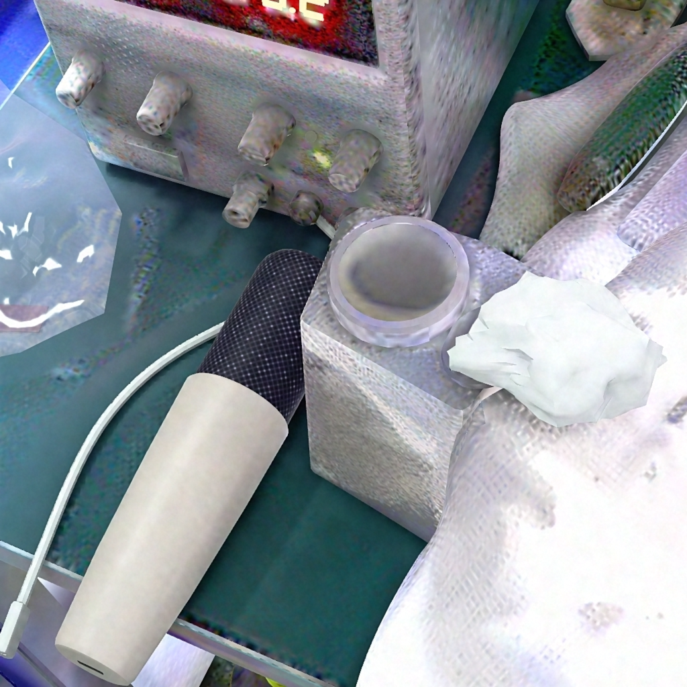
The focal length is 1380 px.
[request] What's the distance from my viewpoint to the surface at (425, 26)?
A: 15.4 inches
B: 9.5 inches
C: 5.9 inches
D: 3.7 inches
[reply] A
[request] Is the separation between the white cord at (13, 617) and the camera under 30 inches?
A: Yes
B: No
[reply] A
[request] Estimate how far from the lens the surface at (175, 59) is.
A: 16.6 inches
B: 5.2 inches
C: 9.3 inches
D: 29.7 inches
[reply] A
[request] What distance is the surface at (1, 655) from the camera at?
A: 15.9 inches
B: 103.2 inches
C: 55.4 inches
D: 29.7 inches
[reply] A
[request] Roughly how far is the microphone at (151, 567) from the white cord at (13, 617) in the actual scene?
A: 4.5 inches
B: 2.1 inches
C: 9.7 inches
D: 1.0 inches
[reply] B
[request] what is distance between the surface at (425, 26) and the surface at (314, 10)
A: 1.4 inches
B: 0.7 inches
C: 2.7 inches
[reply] A
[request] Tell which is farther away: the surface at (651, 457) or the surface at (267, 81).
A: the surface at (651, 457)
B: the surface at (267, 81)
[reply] B
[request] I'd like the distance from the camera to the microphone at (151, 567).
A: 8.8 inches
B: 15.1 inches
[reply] B
